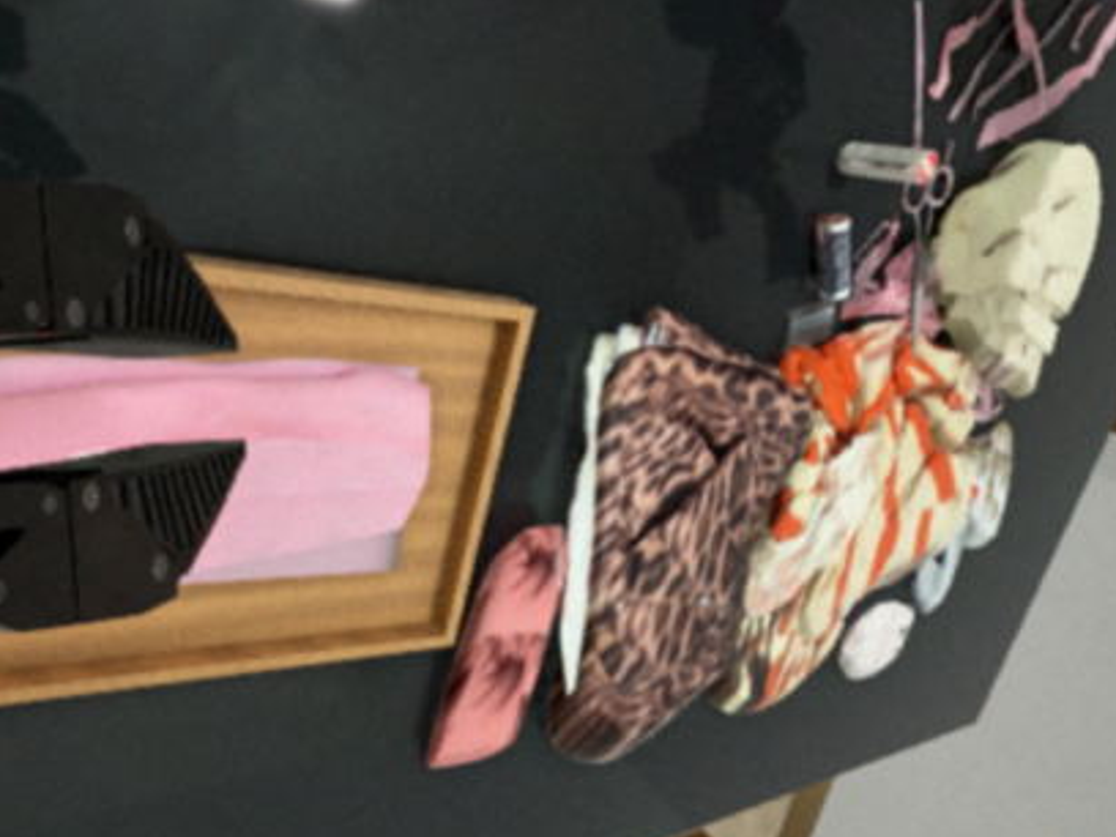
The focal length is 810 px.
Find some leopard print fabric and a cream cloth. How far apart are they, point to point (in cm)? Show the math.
Leopard print fabric: at (655, 581), depth ≈ 55.6 cm
Cream cloth: at (1002, 288), depth ≈ 67.0 cm
Gap in the image plane ≈ 38.4 cm
Depth gap = 67.0 - 55.6 = 11.4 cm
Total distance = √(gap in the image plane² + depth gap²) = √(38.4² + 11.4²) = 40.1 cm
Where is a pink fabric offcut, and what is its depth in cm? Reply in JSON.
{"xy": [1054, 94], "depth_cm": 64.2}
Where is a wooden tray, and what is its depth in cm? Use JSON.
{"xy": [463, 537], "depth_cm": 49.2}
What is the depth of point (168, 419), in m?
0.363
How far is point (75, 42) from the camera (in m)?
0.323
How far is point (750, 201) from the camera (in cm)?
53.0
